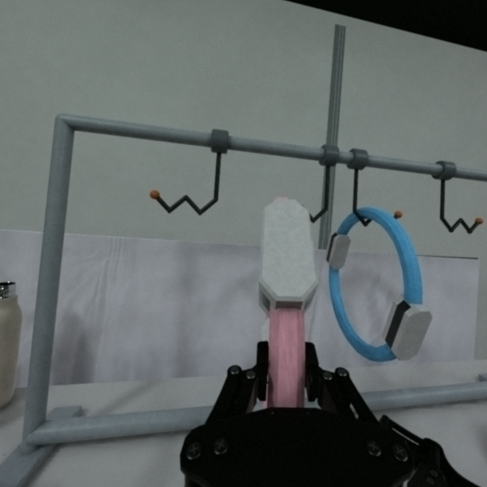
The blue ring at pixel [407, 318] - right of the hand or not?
Yes.
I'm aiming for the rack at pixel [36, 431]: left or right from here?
left
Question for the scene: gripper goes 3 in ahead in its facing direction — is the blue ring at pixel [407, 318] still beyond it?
Yes.
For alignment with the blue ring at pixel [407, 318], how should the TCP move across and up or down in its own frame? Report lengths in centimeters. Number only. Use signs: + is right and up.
(17.8, -7.7)
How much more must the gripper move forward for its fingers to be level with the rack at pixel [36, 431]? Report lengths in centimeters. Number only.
14.9
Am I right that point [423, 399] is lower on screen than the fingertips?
Yes.
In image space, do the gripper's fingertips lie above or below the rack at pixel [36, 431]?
Above.
